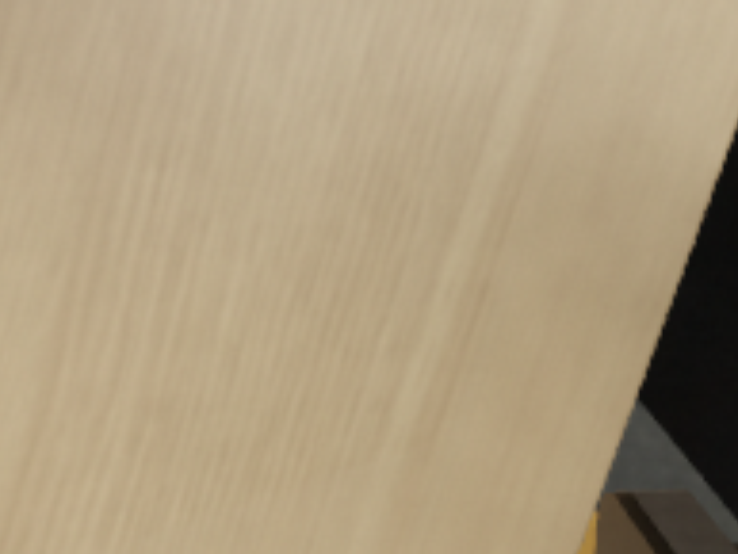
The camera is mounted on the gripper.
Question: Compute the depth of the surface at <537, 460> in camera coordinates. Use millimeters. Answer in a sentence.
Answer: The surface at <537, 460> is at a depth of 468 millimeters.

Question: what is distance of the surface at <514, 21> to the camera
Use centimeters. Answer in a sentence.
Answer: From where the picture was taken, the surface at <514, 21> is about 43.4 centimeters away.

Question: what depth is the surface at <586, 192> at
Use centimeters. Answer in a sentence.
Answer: The surface at <586, 192> is at a depth of 44.9 centimeters.

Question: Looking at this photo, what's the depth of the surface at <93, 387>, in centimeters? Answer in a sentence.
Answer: Along the camera's viewing axis, the surface at <93, 387> is 44.6 centimeters out.

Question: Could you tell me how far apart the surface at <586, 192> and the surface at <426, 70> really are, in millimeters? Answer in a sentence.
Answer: The straight-line distance between the surface at <586, 192> and the surface at <426, 70> is 54 millimeters.

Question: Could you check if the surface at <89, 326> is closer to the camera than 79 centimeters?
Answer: Yes.

